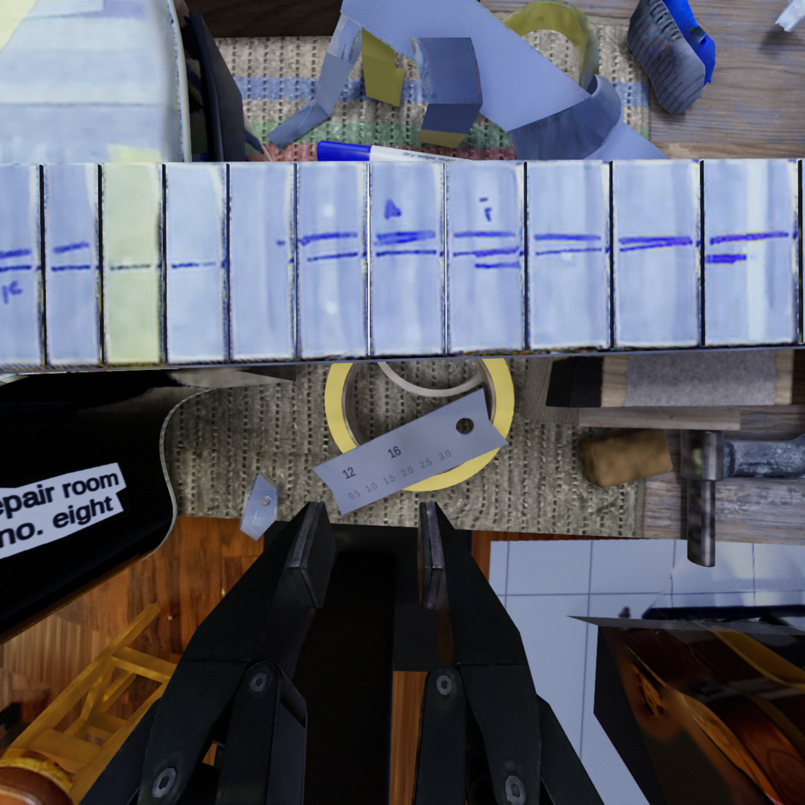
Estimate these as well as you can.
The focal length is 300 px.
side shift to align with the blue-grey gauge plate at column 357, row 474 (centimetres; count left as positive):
1.5
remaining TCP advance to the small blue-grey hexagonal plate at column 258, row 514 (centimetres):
4.8
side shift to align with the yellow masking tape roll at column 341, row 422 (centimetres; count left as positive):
2.2
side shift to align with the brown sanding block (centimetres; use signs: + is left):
-12.1
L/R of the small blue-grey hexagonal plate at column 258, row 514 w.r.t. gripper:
left
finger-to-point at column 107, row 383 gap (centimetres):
11.4
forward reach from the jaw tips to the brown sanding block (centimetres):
5.7
